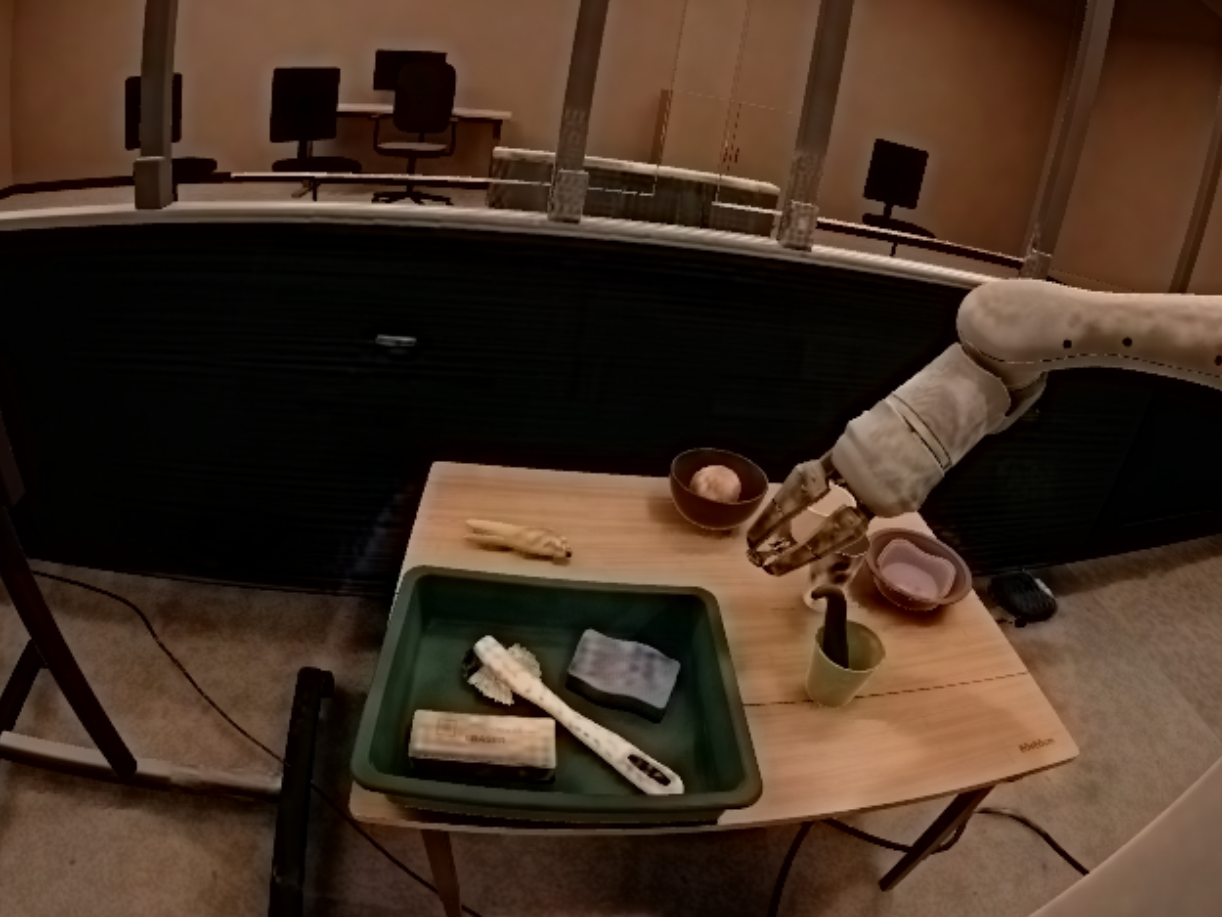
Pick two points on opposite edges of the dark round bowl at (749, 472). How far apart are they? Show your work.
Actual size ~ 13.3 cm
Opposite edges: (668, 481), (764, 497)
Size in the image = sqrt((764 - 668)**2 + (497 - 481)**2) = 97 px
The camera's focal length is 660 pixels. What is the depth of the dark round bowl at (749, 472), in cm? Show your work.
Depth = focal length * actual size / size in the image = 660 * 13.3 / 97 = 90.5 cm
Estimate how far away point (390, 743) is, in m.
0.511
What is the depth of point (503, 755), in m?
0.515
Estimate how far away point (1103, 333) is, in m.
0.425
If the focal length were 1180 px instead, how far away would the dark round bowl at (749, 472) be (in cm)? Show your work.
Depth = focal length * actual size / size in the image = 1180 * 13.3 / 97 = 161.8 cm
